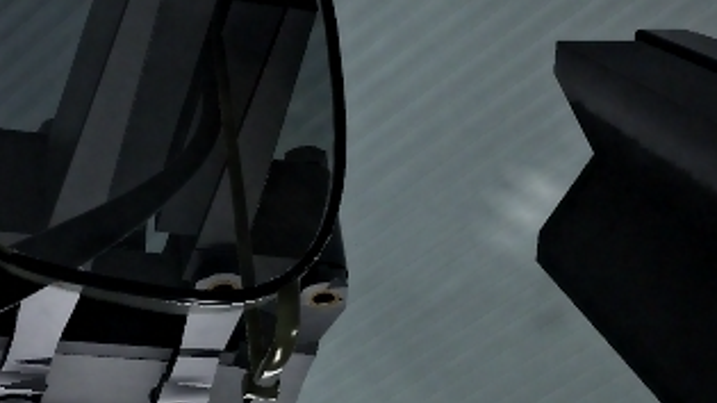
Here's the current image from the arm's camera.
1. Of the two, pixel (672, 194) and the thin metal framed glasses at (85, 46), which is closest to the camera?
pixel (672, 194)
2. Pick the nearer of pixel (699, 372) and pixel (108, 369).
pixel (699, 372)
3. What's the as-the-crow-flies distance from pixel (672, 194) to pixel (643, 237)?
0.6 cm
4. What is the distance between the thin metal framed glasses at (85, 46) and pixel (699, 372), measured point to point?
7.6 cm
5. How far is pixel (108, 369) to pixel (224, 356)?
2.4 cm
